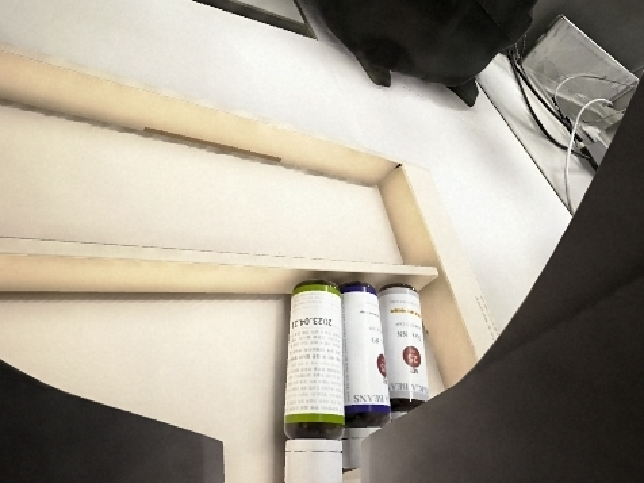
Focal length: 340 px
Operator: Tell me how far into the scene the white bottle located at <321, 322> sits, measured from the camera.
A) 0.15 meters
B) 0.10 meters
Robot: A
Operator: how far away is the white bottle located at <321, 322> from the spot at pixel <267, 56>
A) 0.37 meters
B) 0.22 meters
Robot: B
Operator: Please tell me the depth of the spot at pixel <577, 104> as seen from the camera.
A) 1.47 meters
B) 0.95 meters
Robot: B
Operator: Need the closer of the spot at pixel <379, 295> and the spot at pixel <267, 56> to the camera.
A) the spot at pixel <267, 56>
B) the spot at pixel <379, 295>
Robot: B
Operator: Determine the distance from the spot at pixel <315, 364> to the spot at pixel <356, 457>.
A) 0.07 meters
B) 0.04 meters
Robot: B
